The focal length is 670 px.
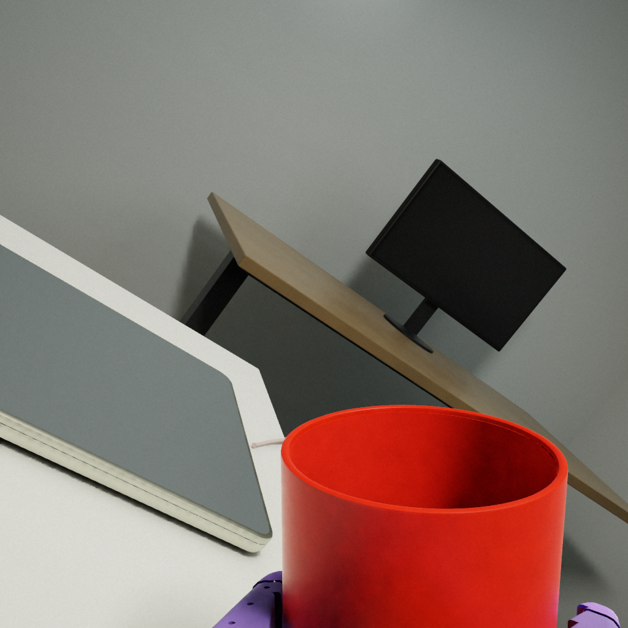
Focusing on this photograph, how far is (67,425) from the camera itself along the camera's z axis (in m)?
0.324

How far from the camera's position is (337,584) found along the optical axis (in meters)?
0.138

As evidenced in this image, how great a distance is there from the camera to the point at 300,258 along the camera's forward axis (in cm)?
203.2

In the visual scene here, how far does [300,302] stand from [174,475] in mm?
1072

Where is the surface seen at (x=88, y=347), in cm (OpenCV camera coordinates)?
(-14.2, 2.1, 41.8)

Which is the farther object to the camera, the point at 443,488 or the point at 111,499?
the point at 111,499

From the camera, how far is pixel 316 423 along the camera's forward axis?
7.07 inches

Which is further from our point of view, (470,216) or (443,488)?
(470,216)

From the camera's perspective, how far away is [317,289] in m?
1.647

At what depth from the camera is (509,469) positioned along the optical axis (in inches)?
7.01

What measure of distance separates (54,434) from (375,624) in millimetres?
221

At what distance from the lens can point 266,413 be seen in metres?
0.584

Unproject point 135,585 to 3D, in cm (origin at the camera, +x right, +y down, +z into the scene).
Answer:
(-7.6, 11.6, 28.3)

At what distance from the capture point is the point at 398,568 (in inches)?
5.15

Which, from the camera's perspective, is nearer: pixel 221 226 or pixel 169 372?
pixel 169 372

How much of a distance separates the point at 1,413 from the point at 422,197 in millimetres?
1780

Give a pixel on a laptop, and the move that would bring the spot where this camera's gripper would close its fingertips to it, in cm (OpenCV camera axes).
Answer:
[174,438], offset (-8.9, -0.4, 19.9)

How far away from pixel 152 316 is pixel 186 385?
0.519ft
